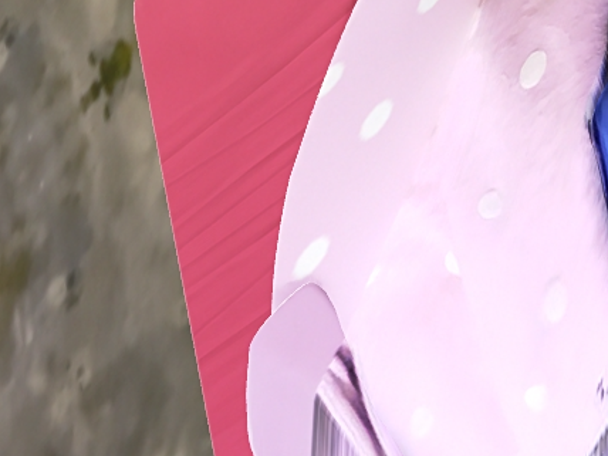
Operator: From the camera's point of view, is the spot at column 198, row 239 or the pink polka dot cloth seen at column 424, row 161 farther away?
Options: the pink polka dot cloth seen at column 424, row 161 | the spot at column 198, row 239
Robot: the spot at column 198, row 239
Operator: In terms of distance to the camera, which is greater: the spot at column 354, row 276 or the spot at column 223, row 297?
Options: the spot at column 223, row 297 | the spot at column 354, row 276
Robot: the spot at column 223, row 297
Operator: Is the gap between the camera and the spot at column 252, row 186 smaller than 0.8 metres?
Options: No | Yes
Robot: No
Operator: Identify the one closer to the camera: the spot at column 236, row 131 or the spot at column 389, row 375.
Options: the spot at column 236, row 131 | the spot at column 389, row 375
Robot: the spot at column 389, row 375
Operator: Can you measure the pink polka dot cloth seen at column 424, row 161 to the spot at column 354, row 276?
Options: 0.066 metres | 0.129 metres | 0.034 metres
Robot: 0.066 metres
Operator: Compute the depth of the spot at column 590, row 382 in camera coordinates.
Options: 1.941 metres | 0.458 metres | 0.943 metres
Robot: 0.943 metres
